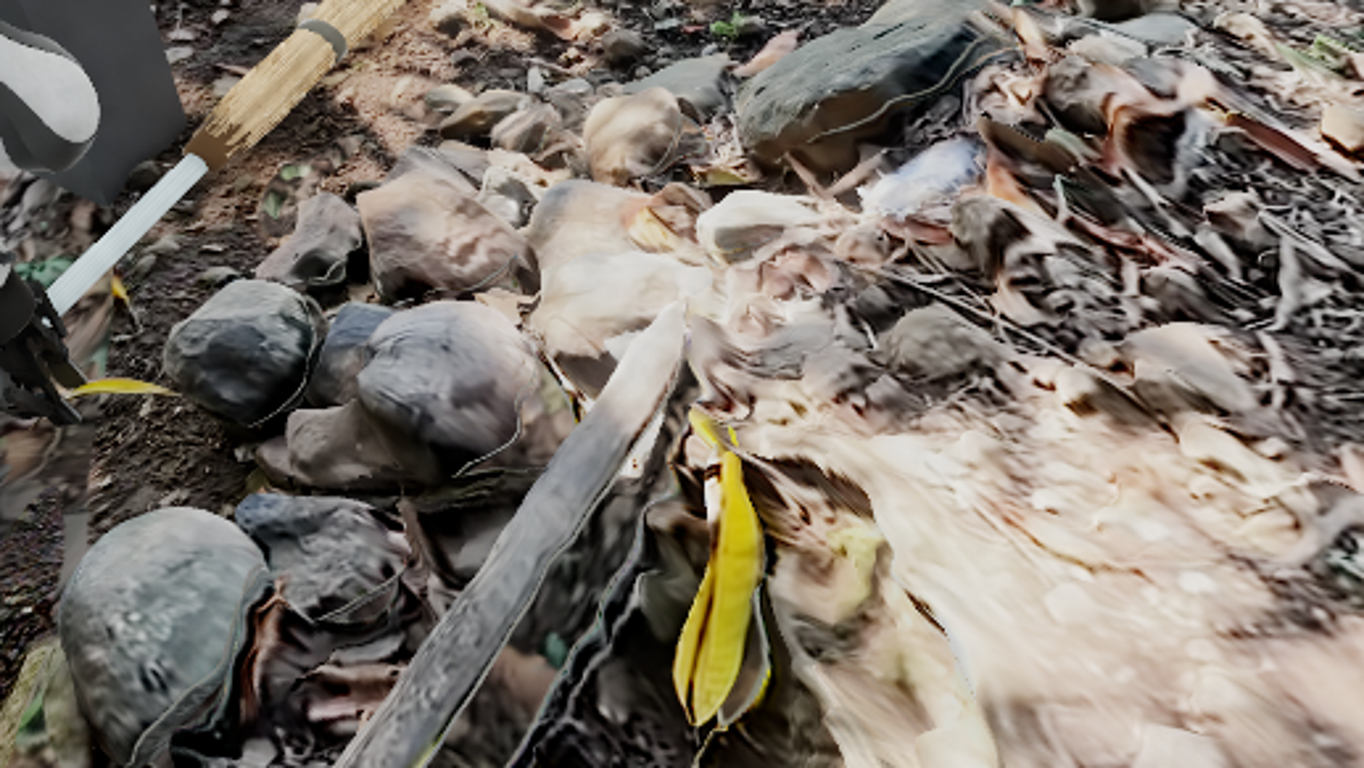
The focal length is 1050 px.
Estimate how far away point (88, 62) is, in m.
1.06
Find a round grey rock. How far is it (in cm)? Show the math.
Location: (143, 676)
Edge pixels: (79, 564), (221, 681)
Size in pixels = sqrt((221 - 79)^2 + (681 - 564)^2) = 184 px
Actual size: about 13.1 cm
Depth = focal length * actual size / size in pixels = 1050 * 13.1 / 184 = 74.8 cm
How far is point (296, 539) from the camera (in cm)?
77.9
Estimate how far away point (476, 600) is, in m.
0.70
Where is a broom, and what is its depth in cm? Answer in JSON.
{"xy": [220, 138], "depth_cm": 114.3}
